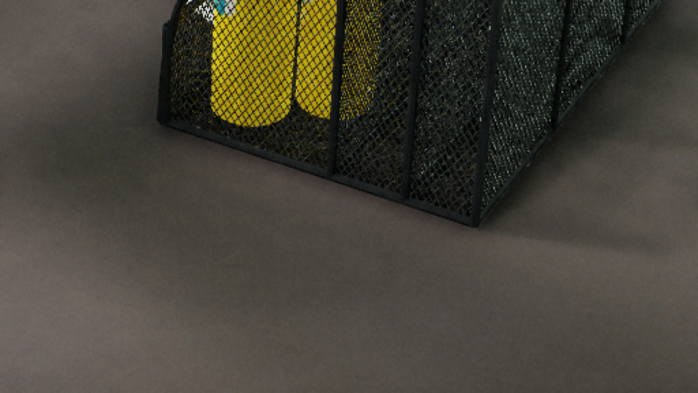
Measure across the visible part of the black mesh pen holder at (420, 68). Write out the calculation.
True span ≈ 15.6 cm
Edge pixels: (157, 113), (569, 113)
Span in the image = 569 - 157 = 412 px
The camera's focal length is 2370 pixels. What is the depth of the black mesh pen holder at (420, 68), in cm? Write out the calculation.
Depth = focal length * true span / span in the image = 2370 * 15.6 / 412 = 89.7 cm
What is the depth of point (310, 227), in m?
0.847
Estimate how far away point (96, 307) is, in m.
0.801
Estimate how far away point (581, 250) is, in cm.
84.4
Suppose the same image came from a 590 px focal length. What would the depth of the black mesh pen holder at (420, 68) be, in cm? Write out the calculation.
Depth = focal length * true span / span in the image = 590 * 15.6 / 412 = 22.3 cm
